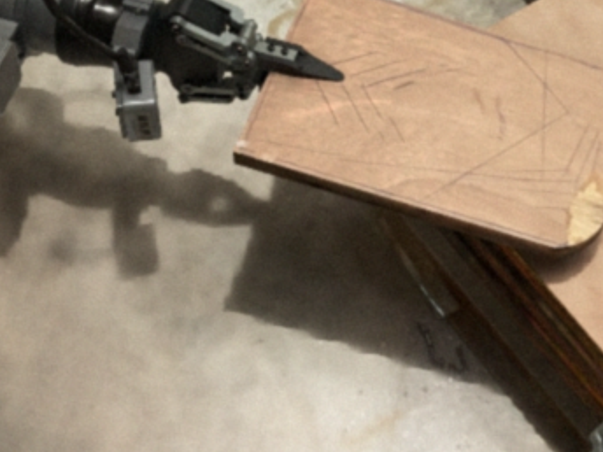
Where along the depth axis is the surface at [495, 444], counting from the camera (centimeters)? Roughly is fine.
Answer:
86cm
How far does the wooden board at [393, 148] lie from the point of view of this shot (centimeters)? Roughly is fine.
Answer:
79cm
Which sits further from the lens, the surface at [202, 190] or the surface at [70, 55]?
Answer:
the surface at [202, 190]
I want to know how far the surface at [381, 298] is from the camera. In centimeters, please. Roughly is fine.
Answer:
92cm
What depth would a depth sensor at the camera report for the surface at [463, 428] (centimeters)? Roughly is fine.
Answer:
86cm
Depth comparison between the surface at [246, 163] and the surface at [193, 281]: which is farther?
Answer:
the surface at [193, 281]
